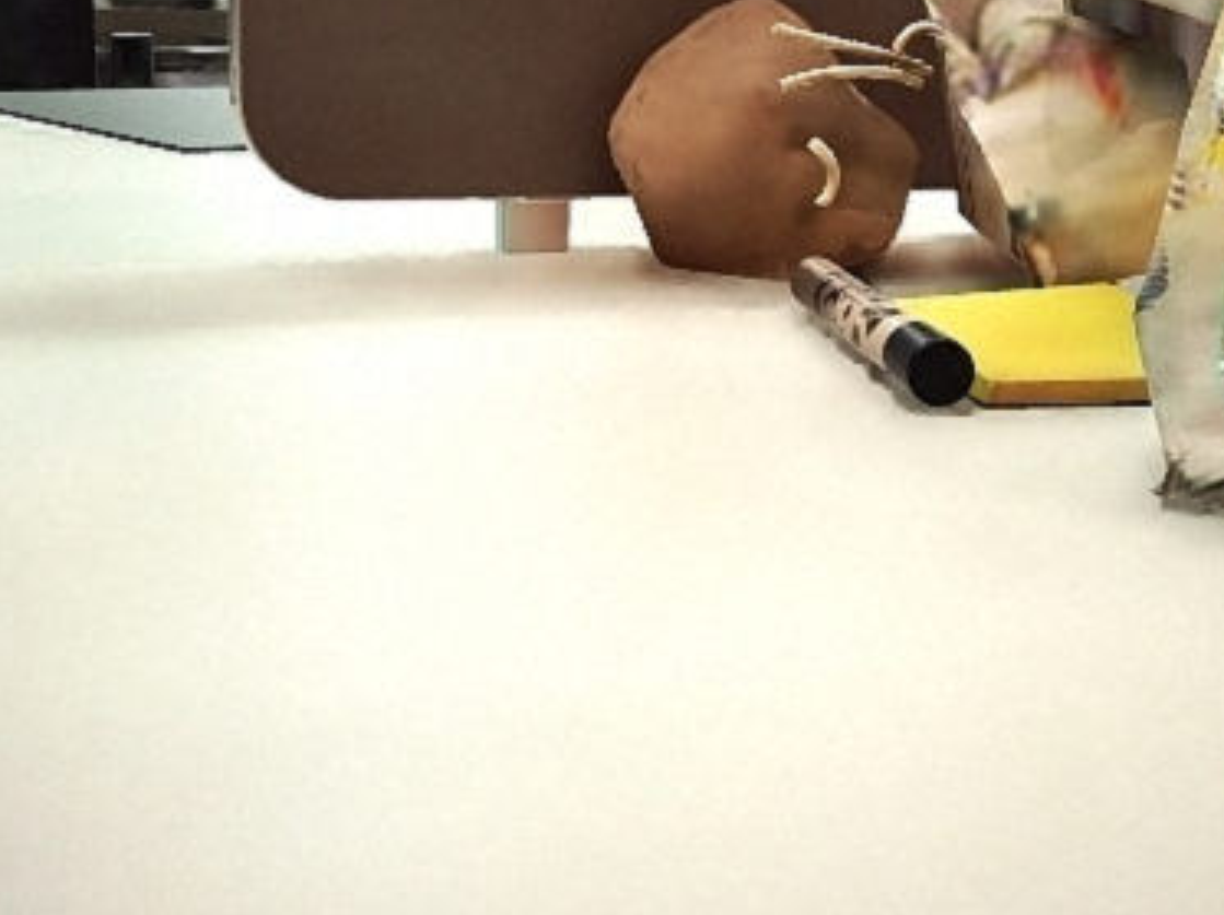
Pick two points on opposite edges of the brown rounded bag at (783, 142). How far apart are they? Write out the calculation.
Physical size ≈ 10.1 cm
Edge pixels: (613, 113), (915, 165)
Apparent size = sqrt((915 - 613)^2 + (165 - 113)^2) = 306 px
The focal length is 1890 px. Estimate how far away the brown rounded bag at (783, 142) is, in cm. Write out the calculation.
Depth = focal length * physical size / apparent size = 1890 * 10.1 / 306 = 62.4 cm
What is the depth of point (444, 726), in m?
0.248
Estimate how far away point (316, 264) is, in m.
0.611
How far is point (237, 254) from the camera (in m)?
0.626
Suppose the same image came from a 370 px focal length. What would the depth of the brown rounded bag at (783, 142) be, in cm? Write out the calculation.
Depth = focal length * physical size / apparent size = 370 * 10.1 / 306 = 12.2 cm
